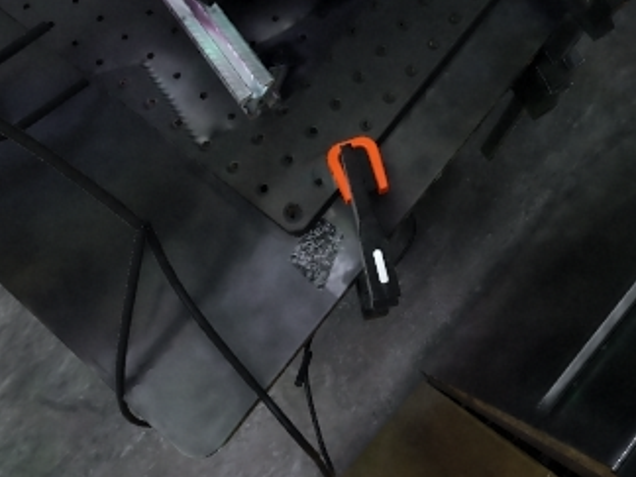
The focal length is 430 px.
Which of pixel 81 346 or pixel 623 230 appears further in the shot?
pixel 623 230

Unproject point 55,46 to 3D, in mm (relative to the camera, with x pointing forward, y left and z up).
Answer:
(321, 184, 136)

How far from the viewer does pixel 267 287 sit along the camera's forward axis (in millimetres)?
283

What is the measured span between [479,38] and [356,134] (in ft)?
0.408

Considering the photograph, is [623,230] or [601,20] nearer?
[601,20]

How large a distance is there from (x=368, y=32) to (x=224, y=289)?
0.664ft

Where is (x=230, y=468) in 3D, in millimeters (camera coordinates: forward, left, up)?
(954, 187, -509)

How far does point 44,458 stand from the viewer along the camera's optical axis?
99.7 centimetres

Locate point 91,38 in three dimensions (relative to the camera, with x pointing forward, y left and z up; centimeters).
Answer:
(32.0, 15.9, 14.2)

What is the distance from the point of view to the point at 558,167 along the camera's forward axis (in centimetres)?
102.6

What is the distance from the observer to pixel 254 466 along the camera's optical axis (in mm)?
950

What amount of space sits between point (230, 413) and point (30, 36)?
0.884 feet

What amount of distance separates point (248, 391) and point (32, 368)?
1010 millimetres

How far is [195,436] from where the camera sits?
10.48 inches

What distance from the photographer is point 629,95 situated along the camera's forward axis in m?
1.049

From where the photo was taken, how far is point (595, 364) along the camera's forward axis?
0.845ft

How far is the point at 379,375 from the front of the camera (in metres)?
0.964

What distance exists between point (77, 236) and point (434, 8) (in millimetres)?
293

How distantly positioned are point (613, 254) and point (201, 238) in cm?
36.1

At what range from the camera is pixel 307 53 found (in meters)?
0.301
